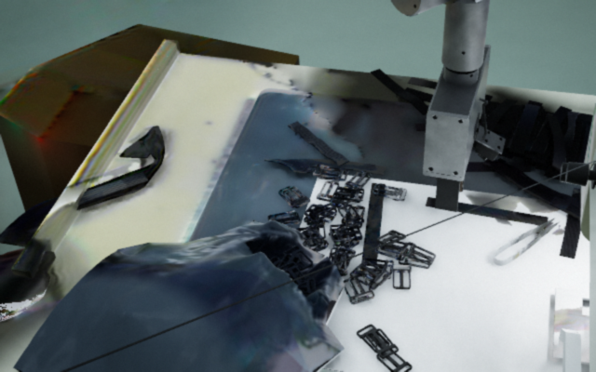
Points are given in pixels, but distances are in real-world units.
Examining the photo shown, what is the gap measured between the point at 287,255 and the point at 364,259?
3.47 inches

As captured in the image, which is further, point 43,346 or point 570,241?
point 570,241

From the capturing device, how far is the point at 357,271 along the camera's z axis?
99.6 cm

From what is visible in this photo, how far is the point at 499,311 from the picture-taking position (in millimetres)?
951

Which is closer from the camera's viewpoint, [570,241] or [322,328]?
[322,328]

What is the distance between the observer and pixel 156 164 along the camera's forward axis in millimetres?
1168

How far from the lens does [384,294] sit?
0.976 metres

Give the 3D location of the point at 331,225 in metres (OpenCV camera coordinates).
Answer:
(0.039, 0.047, 1.048)

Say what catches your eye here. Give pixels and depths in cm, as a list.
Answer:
- black strap (372, 228): 105.3 cm

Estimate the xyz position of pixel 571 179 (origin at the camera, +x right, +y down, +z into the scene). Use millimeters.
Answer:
(209, -5, 680)

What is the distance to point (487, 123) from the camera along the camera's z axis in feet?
3.872

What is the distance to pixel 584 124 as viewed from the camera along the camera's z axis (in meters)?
1.181

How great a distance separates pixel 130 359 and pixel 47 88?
93.3 centimetres

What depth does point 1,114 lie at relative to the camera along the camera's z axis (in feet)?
5.202

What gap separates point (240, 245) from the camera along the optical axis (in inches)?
38.26

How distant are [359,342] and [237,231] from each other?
0.642ft

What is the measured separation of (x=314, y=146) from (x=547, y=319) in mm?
388

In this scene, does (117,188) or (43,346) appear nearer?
(43,346)
